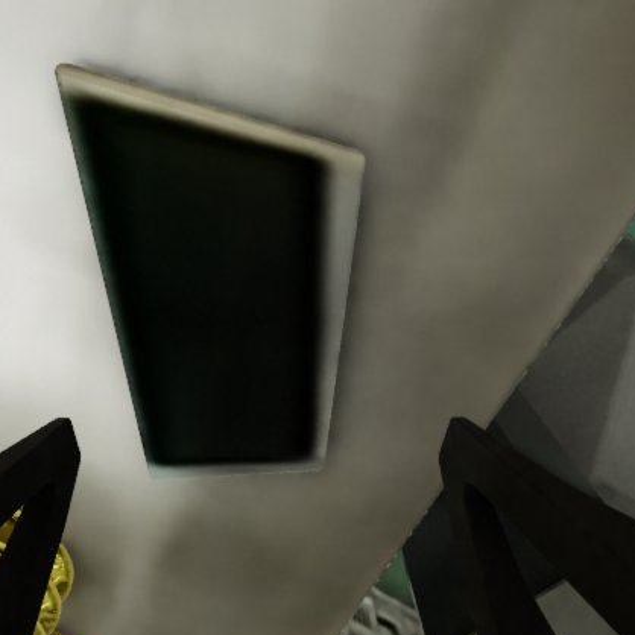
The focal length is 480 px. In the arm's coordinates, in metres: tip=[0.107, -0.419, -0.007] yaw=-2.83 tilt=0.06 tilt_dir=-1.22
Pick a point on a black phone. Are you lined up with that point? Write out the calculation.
Black phone: pixel (246, 196)
Going straight down, the gripper lands at: (261, 328)
Gap right in the image: about -0.005 m
Gap up in the image: about 0.043 m
Image right, in the arm's axes = (cos(yaw), sin(yaw)) = (cos(-2.83), sin(-2.83)) = (-0.952, -0.307)
Image up, in the arm's axes = (-sin(yaw), cos(yaw)) = (0.307, -0.952)
Move = gap right * image right + gap up * image up = -0.005 * (-0.952, -0.307) + 0.043 * (0.307, -0.952) = (0.018, -0.039) m
Target = tip + move = (0.107, -0.419) + (0.018, -0.039) = (0.125, -0.458) m
Distance to move = sqrt(0.018^2 + (-0.039)^2) = 0.043 m
Lined up (within 0.02 m)? 0.043 >= 0.02, so no
